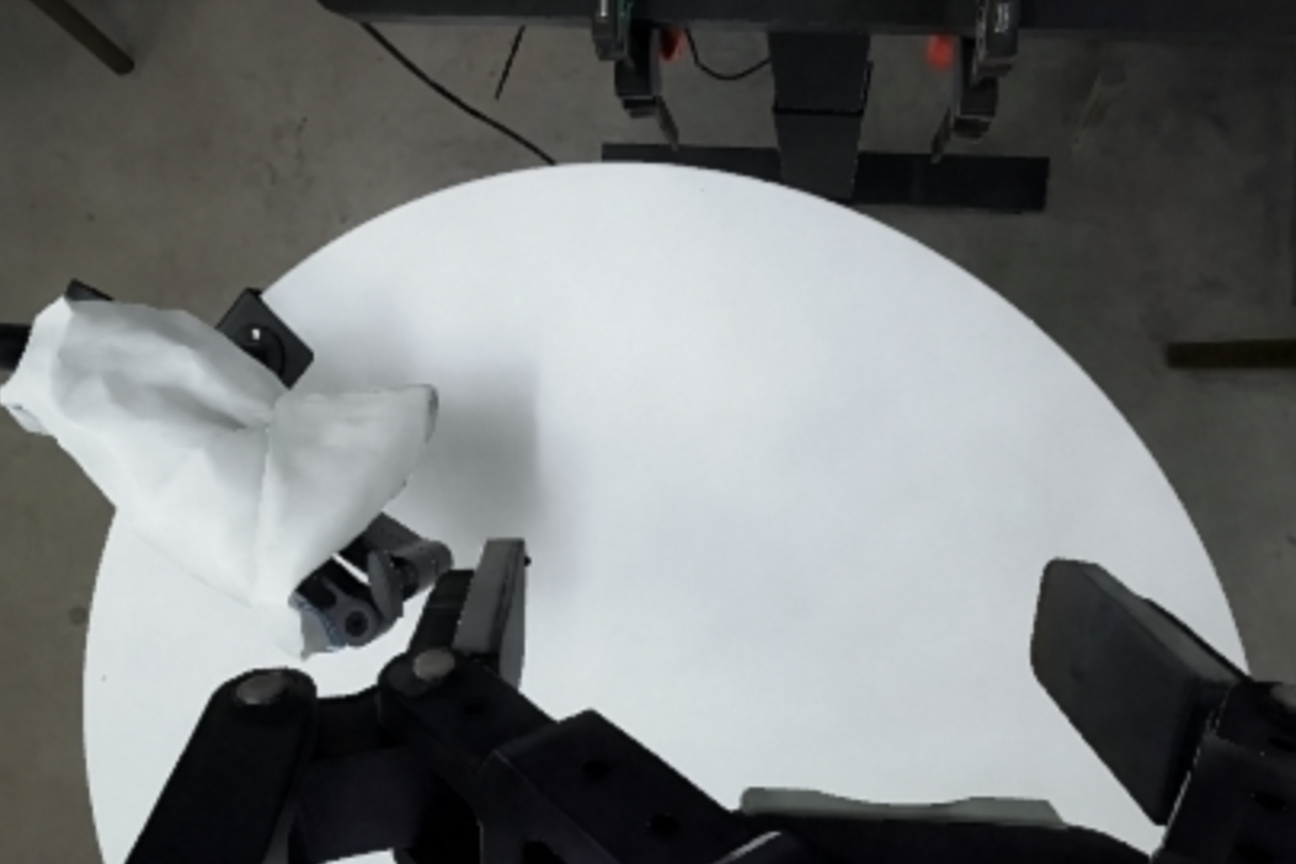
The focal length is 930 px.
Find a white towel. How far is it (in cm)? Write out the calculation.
Pixel: (180, 430)
Endpoints: (12, 377), (368, 524)
Size in pixels = √((368 − 12)² + (524 − 377)²) = 385 px
Physical size ≈ 20.9 cm
Distance from the camera = focal length × physical size / size in pixels = 930 × 20.9 / 385 = 50.5 cm
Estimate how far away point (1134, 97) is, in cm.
124.3
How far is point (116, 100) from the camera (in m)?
1.625
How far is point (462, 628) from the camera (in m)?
0.122
